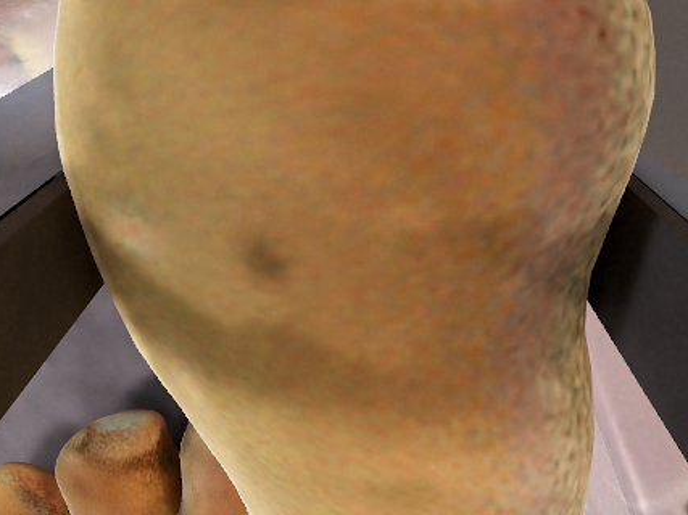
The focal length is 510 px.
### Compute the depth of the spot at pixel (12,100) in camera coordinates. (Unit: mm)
212 mm

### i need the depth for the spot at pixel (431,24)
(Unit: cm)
4.0 cm

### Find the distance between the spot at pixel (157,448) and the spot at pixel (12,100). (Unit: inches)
6.3 in

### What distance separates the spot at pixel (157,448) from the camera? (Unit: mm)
216 mm

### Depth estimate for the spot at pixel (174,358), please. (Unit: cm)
5.5 cm

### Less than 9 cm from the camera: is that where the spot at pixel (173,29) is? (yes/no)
yes

